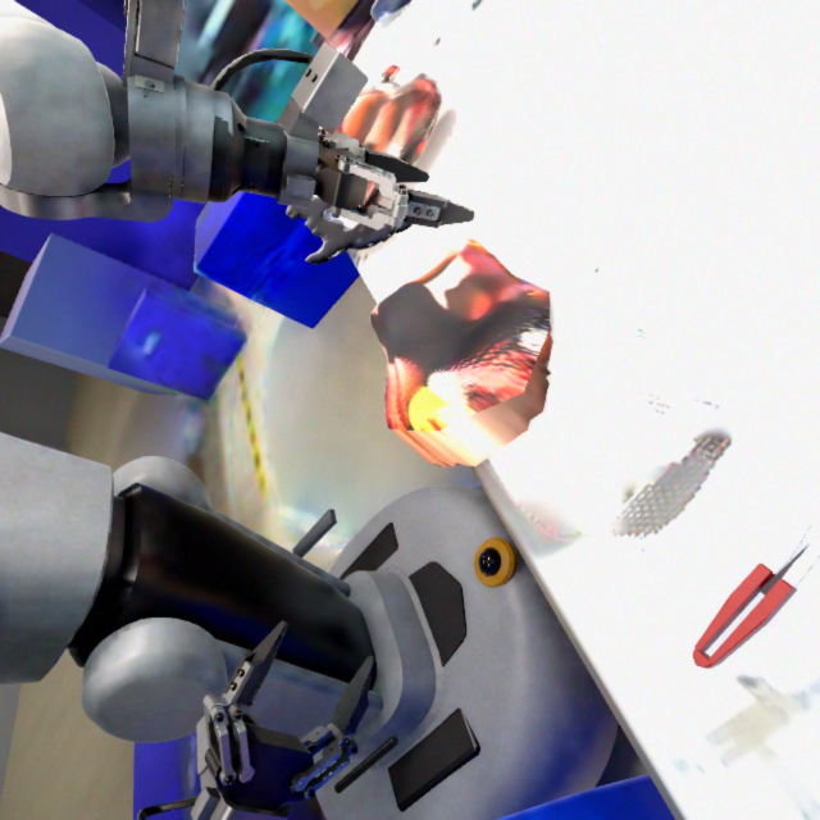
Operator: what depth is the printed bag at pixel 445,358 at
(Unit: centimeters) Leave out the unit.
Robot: 55.2
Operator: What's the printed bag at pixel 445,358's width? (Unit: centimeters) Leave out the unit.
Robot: 20.1
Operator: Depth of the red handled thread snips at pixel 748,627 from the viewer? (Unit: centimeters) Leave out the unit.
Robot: 31.4
